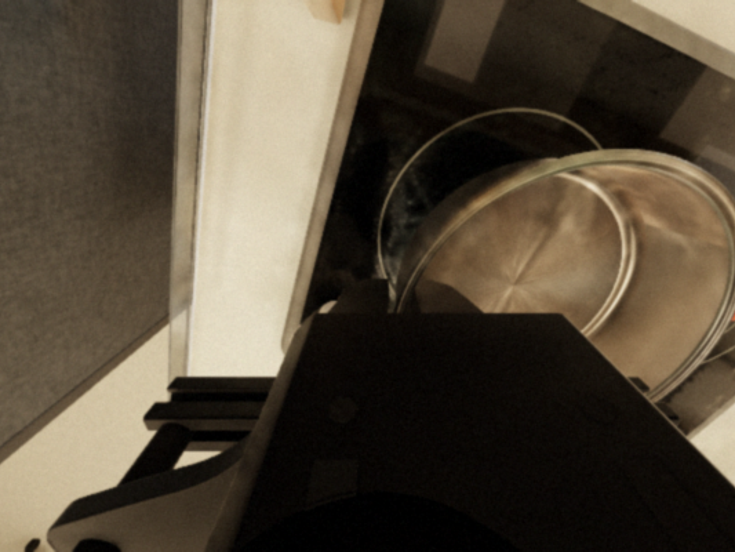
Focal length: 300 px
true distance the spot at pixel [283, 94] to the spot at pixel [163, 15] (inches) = 9.8
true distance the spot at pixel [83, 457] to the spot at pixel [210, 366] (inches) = 70.0
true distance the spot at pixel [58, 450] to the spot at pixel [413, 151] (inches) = 77.1
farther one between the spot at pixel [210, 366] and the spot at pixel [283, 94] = spot at pixel [210, 366]
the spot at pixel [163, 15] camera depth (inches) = 10.3
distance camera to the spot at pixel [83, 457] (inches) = 53.3
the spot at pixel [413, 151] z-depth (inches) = 4.8
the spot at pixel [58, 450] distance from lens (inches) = 52.6
